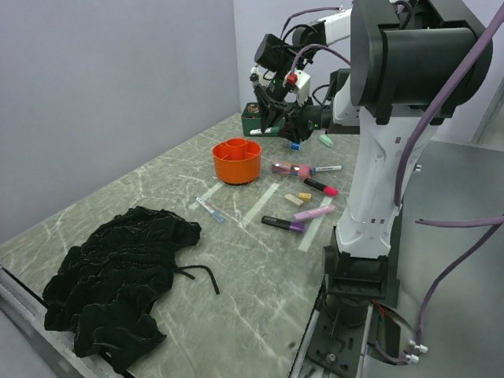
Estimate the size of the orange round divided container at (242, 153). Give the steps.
Physical size: about 14.9 cm
Edges: (236, 138), (236, 185)
Size in pixels = 185 - 138 = 47 px
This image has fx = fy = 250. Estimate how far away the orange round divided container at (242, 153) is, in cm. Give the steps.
Depth = focal length * physical size / size in pixels = 250 * 14.9 / 47 = 79.3 cm
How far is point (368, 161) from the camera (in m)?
0.26
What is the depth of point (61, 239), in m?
0.60
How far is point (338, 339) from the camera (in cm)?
38.2
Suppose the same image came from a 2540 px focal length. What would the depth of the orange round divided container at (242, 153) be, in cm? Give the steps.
Depth = focal length * physical size / size in pixels = 2540 * 14.9 / 47 = 805.2 cm
